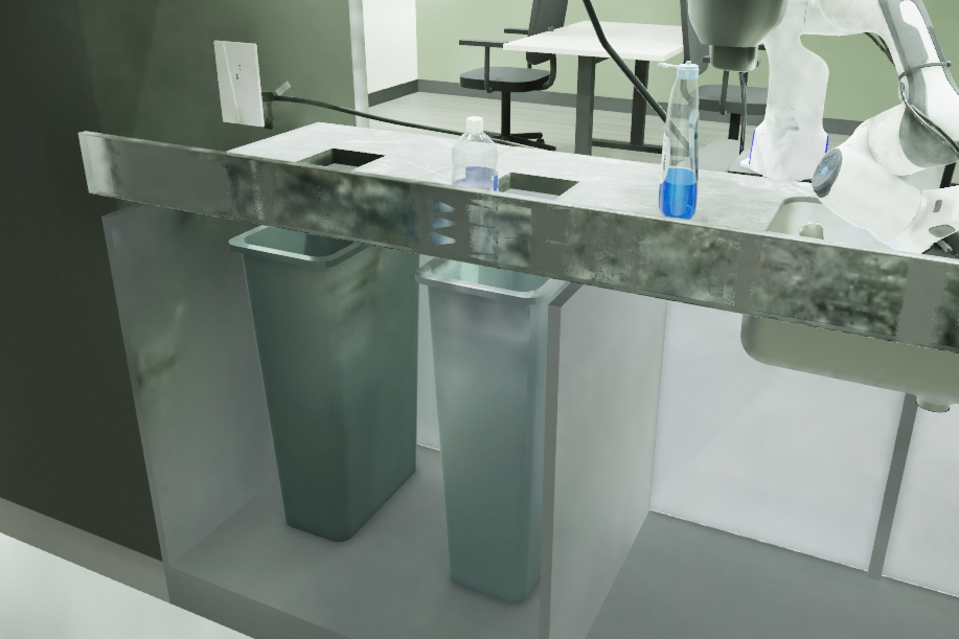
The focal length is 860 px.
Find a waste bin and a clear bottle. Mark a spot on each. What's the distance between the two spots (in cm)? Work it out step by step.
Waste bin: at (327, 385), depth: about 162.5 cm
Clear bottle: at (675, 203), depth: about 131.4 cm
Offset in the image plane: about 67.4 cm
Depth offset = 162.5 - 131.4 = 31.1 cm
Total distance = sqrt(offset in the image plane^2 + depth offset^2) = sqrt(67.4^2 + 31.1^2) = 74.2 cm
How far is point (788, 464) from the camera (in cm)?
171.6
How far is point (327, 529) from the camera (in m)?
1.777
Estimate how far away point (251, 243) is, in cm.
162.7
